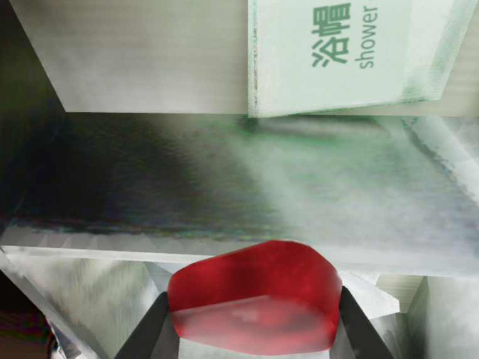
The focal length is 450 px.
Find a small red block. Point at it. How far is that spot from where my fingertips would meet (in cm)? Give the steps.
Where the fingertips would meet: at (252, 306), depth ≈ 10.6 cm
Small red block: at (242, 301), depth ≈ 8.6 cm
Ahead = object depth - fingertip depth = 8.6 - 10.6 = -2.0 cm
Right of the fingertips ≈ -0.2 cm
Down from the fingertips ≈ -0.8 cm
Total distance = sqrt(ahead^2 + right^2 + down^2) = sqrt((-2.0)^2 + (-0.2)^2 + (-0.8)^2) = 2.2 cm
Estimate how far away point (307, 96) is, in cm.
20.3
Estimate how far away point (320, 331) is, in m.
0.093
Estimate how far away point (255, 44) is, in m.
0.189
